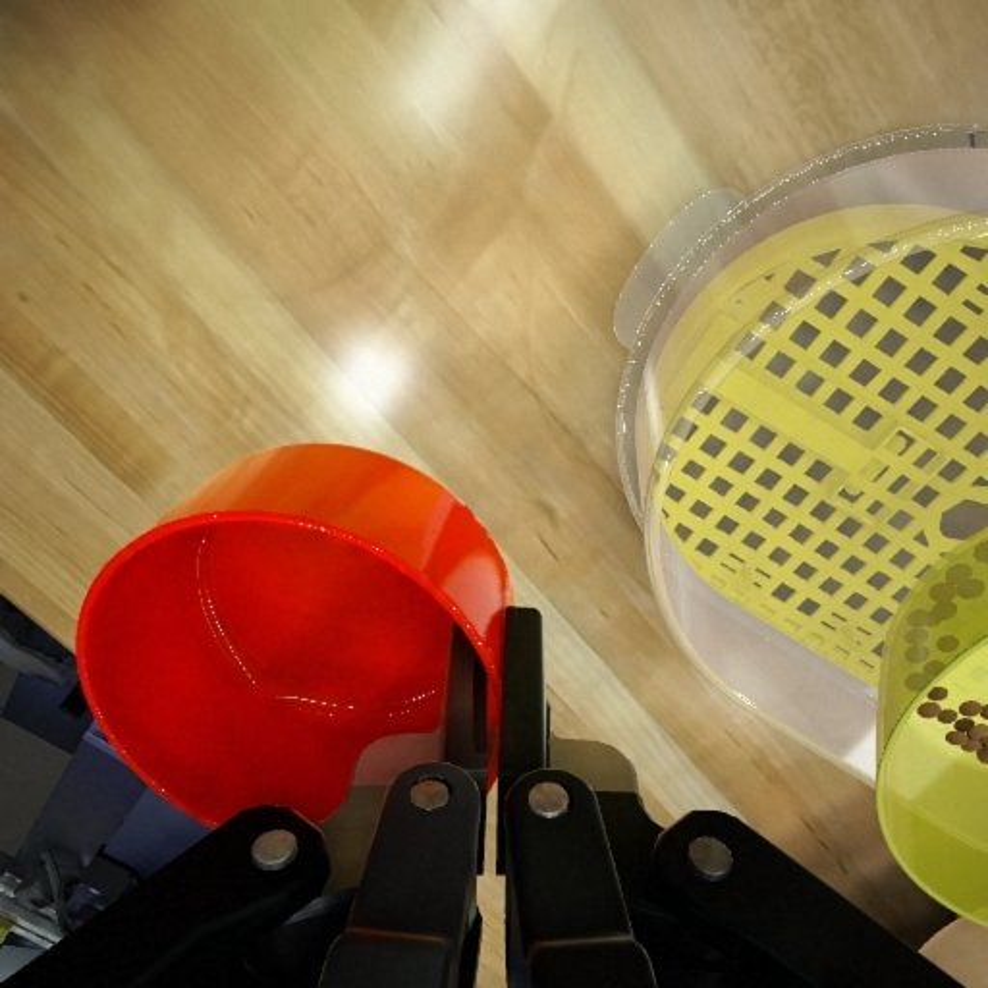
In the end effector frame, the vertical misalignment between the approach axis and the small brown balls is 7.1cm down.
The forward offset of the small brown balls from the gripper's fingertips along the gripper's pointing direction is 5.2cm.
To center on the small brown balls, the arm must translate right.
